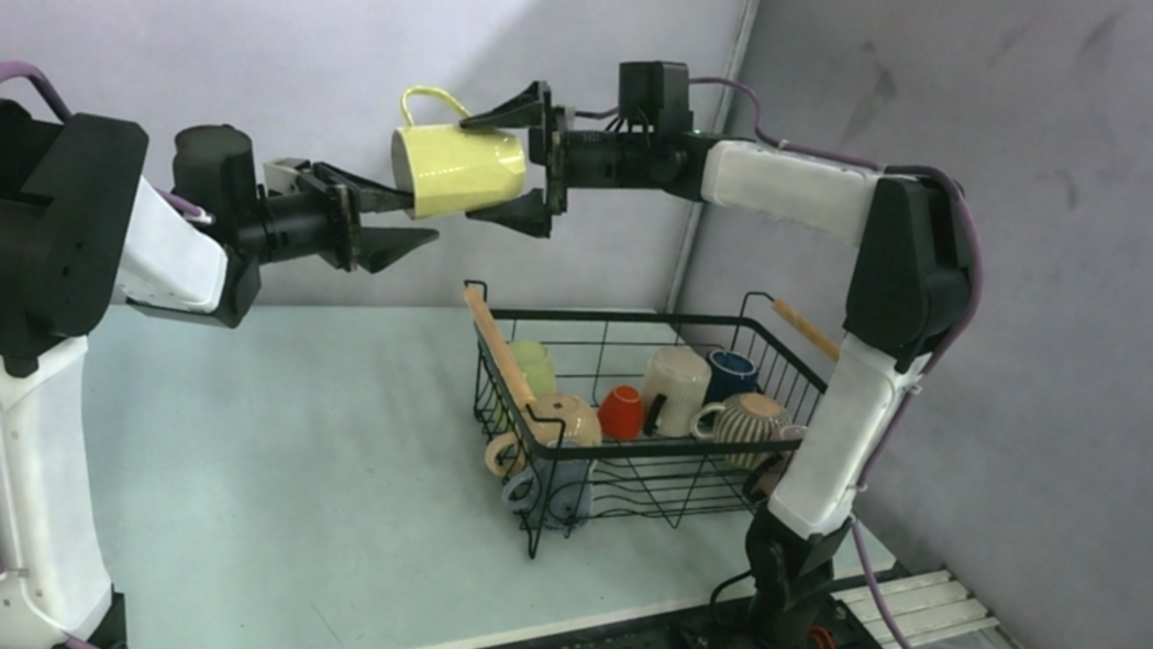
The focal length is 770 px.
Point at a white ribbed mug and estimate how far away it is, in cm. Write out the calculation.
Position in the image: (666, 373)
Edges: (658, 434), (686, 348)
Size in the image = √((686 − 658)² + (434 − 348)²) = 90 px
Real size ≈ 12.5 cm
Depth = focal length × real size / size in the image = 770 × 12.5 / 90 = 106.9 cm
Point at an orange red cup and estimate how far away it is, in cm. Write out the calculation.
Position in the image: (612, 410)
Edges: (619, 385), (619, 439)
Size in the image = 439 − 385 = 54 px
Real size ≈ 7.3 cm
Depth = focal length × real size / size in the image = 770 × 7.3 / 54 = 104.1 cm
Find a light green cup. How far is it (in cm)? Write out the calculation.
Position in the image: (430, 162)
Edges: (391, 157), (516, 136)
Size in the image = √((516 − 391)² + (157 − 136)²) = 127 px
Real size ≈ 12.4 cm
Depth = focal length × real size / size in the image = 770 × 12.4 / 127 = 75.2 cm
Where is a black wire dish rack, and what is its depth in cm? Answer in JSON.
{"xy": [495, 341], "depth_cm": 81.8}
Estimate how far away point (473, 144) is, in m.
0.71
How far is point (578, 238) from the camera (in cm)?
136.7
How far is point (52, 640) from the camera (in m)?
0.45
